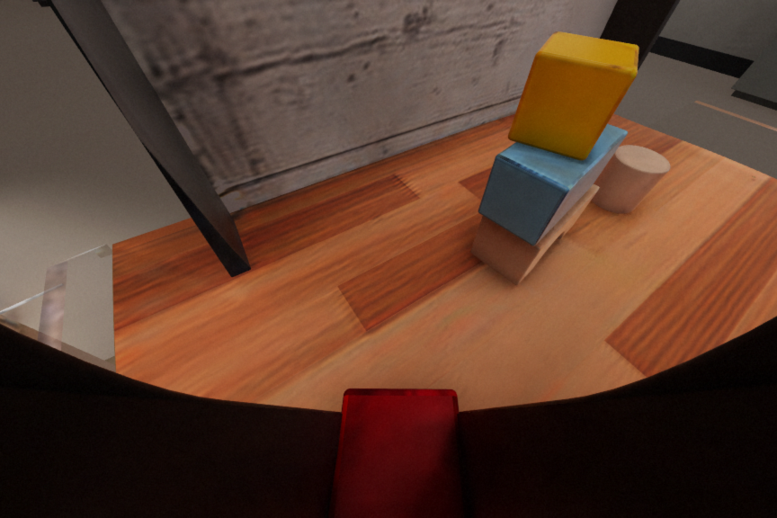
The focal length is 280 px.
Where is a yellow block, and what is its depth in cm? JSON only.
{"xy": [591, 74], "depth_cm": 8.5}
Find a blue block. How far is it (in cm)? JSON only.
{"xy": [531, 179], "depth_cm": 9.9}
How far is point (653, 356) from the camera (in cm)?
11.9
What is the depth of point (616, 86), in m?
0.084
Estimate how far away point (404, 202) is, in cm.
17.5
